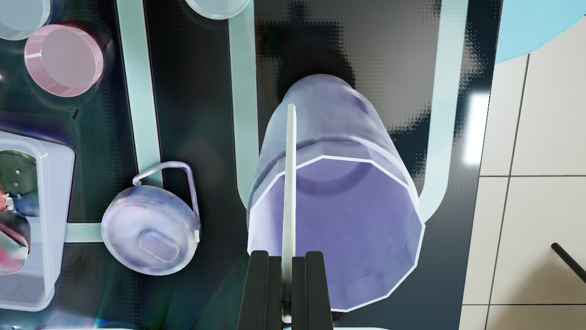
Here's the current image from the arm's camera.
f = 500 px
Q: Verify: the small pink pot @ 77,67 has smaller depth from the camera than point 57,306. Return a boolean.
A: True
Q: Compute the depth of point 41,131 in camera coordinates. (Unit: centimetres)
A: I'd say 46.9 cm.
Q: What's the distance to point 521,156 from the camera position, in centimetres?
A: About 127.5 cm from the camera.
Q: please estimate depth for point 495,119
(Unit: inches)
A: That's 48.9 in.
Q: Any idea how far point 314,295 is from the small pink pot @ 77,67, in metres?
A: I get 0.407 m.
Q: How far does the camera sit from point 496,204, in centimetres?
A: Looks like 132.4 cm.
